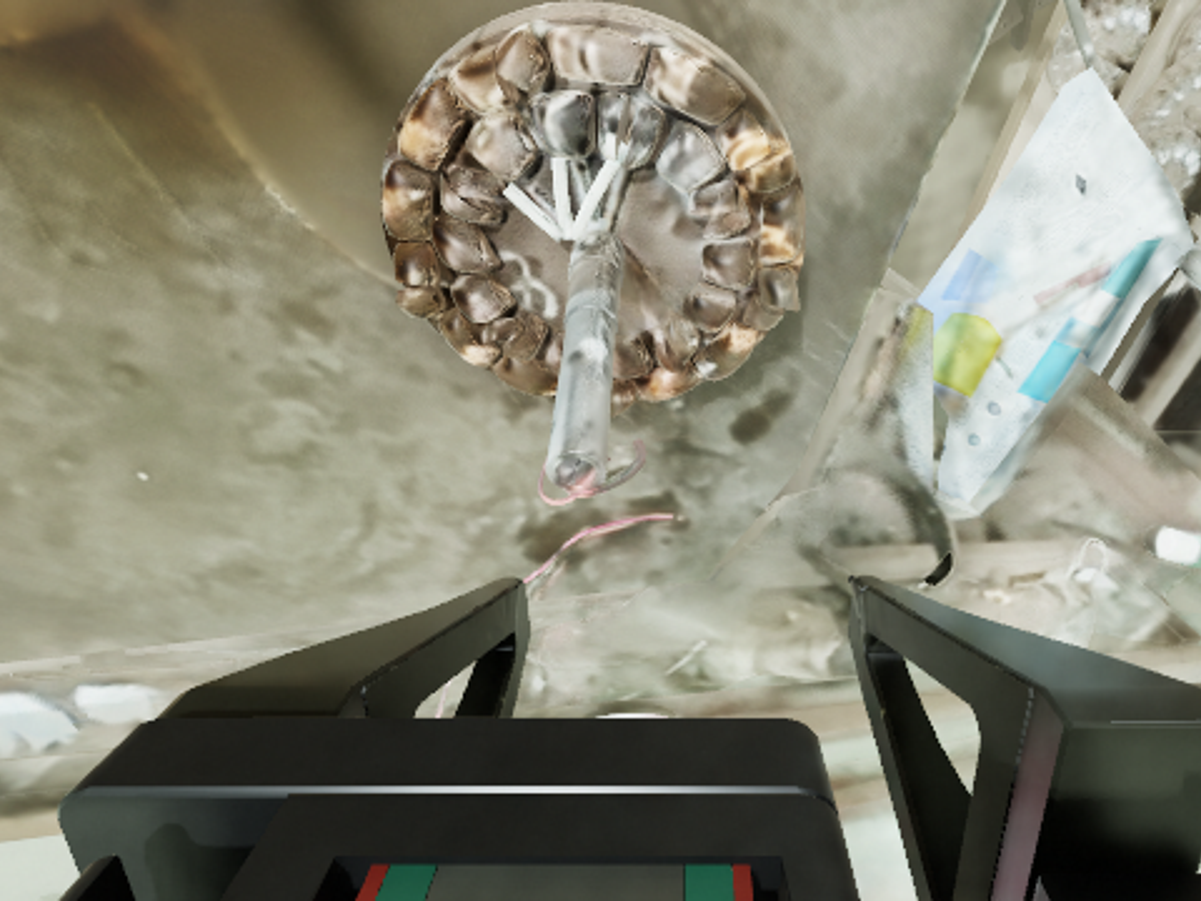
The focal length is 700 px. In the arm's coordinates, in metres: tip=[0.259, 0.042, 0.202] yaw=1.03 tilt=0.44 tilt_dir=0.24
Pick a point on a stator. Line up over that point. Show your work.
Stator: pixel (664, 236)
Where the gripper would land: (562, 308)
Gap right in the image ≈ 0.035 m
Gap up in the image ≈ 0.028 m
Image right, in the arm's axes = (cos(yaw), sin(yaw)) = (cos(1.03), sin(1.03)) = (0.515, 0.857)
Image up, in the arm's axes = (-sin(yaw), cos(yaw)) = (-0.857, 0.515)
Move = gap right × image right + gap up × image up = 0.035 × (0.515, 0.857) + 0.028 × (-0.857, 0.515) = (-0.006, 0.044) m
Goal = tip + move = (0.259, 0.042) + (-0.006, 0.044) = (0.253, 0.086) m
Distance to move = √((-0.006)² + 0.044²) = 0.044 m
Lined up before the move (within 0.02 m)? 0.044 ≥ 0.02, so no
